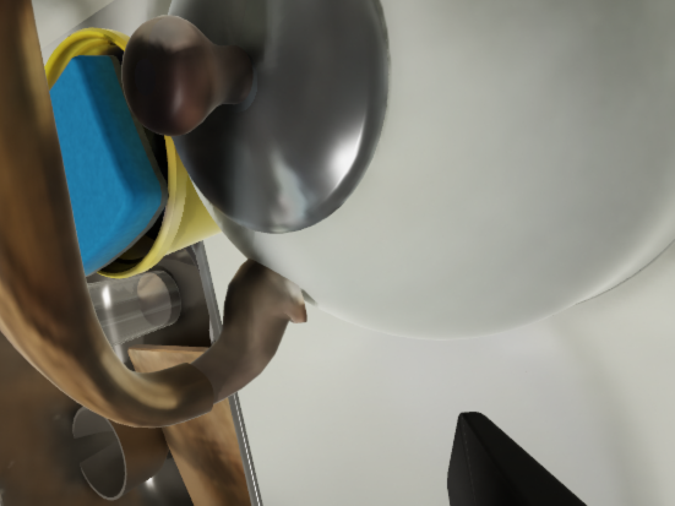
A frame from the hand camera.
Query: In the direction the gripper is pointing, how far off is the kettle lid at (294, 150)? Tell me briefly.
Result: About 109 mm.
Query: In the direction the fingers point, how far is the point at (636, 189) ahead of the jaws? Tell me briefly.
Result: The point at (636, 189) is 103 mm ahead.
Query: How far must I push the gripper forward so the fingertips line up with the point at (483, 189)? Tell me briefly.
Result: Around 96 mm forward.
Query: You're trying to reach the kettle lid. Move left or right? Tell me briefly.
Result: Right for the kettle lid.
Query: How far is the point at (586, 267) from where the fingertips are? Tell me briefly.
Result: Distance is 149 mm.
Query: Is the gripper currently to the right of the point at (636, 189), so that it must move left?
Result: Nope
